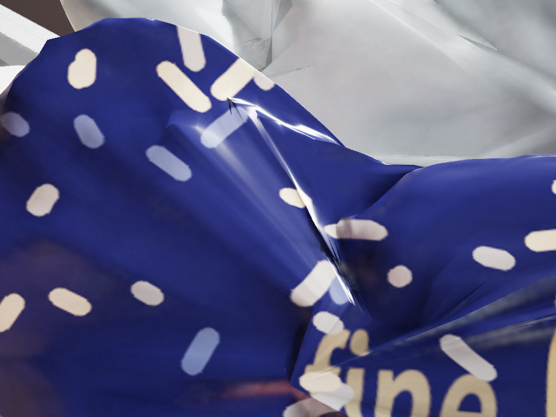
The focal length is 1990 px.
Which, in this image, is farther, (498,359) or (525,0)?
(525,0)

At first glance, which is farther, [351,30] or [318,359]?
[351,30]

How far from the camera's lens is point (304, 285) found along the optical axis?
34.2cm

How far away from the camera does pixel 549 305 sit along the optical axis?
1.081ft

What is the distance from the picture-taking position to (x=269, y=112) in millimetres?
355

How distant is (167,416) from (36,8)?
0.782 m

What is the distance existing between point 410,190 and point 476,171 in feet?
0.038

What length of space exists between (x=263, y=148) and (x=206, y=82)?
0.016m

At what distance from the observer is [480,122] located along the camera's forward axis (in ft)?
1.386

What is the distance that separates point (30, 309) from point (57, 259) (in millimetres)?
11

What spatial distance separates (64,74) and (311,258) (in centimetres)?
5.8

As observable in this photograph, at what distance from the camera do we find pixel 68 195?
14.12 inches

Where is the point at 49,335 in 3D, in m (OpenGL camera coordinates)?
(-0.041, -0.023, -0.360)

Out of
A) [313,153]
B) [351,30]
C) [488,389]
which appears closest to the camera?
[488,389]

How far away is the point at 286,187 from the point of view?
13.87 inches

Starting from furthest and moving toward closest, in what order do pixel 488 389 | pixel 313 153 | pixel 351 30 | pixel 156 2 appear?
pixel 156 2 > pixel 351 30 > pixel 313 153 > pixel 488 389

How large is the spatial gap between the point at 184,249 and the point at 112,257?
0.043 ft

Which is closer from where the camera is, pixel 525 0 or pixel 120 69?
pixel 120 69

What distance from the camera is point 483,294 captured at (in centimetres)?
33.2

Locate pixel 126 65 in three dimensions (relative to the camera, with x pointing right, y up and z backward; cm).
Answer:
(-2.7, 2.6, -36.0)

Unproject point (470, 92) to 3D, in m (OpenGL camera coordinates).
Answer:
(0.041, 0.024, -0.421)

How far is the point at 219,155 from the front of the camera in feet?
1.152

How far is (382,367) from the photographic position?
0.335m
